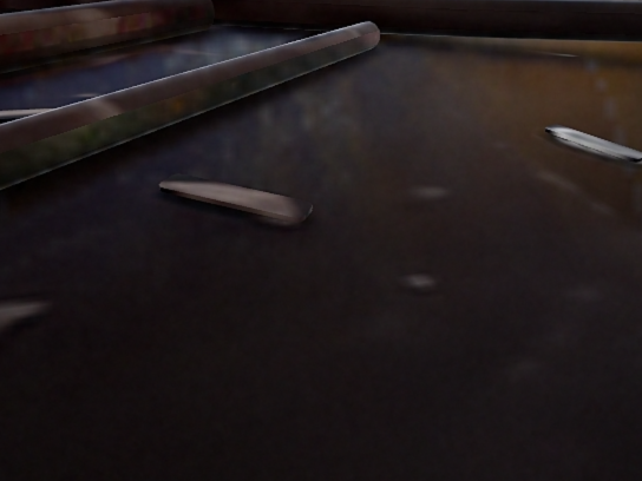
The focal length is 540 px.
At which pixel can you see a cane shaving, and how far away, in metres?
(614, 151), 0.213 metres

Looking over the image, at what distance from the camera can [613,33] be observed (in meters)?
0.38

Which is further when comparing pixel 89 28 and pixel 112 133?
pixel 89 28

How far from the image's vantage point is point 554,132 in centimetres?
22.9

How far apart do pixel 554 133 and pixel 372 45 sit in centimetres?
15.9

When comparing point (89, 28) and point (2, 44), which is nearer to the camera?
point (2, 44)

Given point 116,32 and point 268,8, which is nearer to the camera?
point 116,32

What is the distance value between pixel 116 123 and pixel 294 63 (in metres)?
0.12

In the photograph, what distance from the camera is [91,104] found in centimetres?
17.7

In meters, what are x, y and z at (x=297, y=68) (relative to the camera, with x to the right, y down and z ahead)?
(-0.012, -0.088, 0.275)

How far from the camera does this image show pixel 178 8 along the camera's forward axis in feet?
1.13

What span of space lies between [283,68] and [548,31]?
223mm

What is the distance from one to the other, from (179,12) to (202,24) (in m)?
0.03

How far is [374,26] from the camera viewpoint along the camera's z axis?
34.9 centimetres

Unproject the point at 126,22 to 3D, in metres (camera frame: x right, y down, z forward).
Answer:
(-0.114, -0.127, 0.309)

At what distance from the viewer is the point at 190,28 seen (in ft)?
1.18

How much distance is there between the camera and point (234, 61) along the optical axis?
238 millimetres

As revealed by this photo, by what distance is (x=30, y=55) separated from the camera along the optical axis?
263 millimetres
